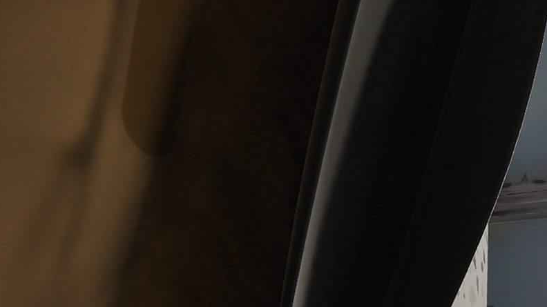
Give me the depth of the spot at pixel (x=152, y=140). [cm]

It's 10.2 centimetres away.

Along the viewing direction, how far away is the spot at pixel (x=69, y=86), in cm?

That's 8.4 centimetres.

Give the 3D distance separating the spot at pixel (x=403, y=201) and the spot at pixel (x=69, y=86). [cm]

My estimate is 14.1 centimetres.

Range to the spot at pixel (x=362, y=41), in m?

Looks like 0.136 metres.

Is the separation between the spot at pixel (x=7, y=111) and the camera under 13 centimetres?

yep

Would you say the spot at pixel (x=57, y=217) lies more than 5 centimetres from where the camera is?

yep

